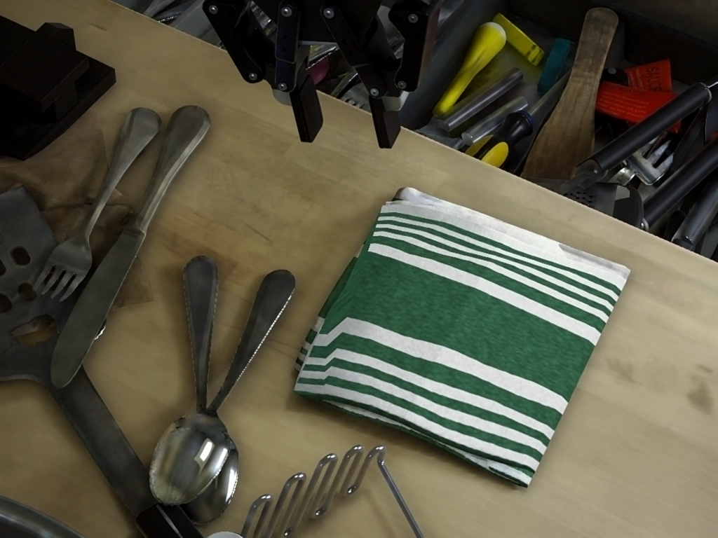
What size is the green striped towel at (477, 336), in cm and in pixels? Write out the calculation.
Physical span ≈ 16.5 cm
Edge pixels: (338, 279), (579, 378)
Span in pixels = √((579 - 338)² + (378 - 279)²) = 261 px
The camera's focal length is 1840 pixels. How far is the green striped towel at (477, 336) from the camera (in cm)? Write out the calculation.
Depth = focal length × physical span / span in pixels = 1840 × 16.5 / 261 = 116.3 cm
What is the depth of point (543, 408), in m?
1.104
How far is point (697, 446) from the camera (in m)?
1.099
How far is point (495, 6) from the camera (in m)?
1.579
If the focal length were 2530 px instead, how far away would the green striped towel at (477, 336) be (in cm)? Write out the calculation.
Depth = focal length × physical span / span in pixels = 2530 × 16.5 / 261 = 159.9 cm
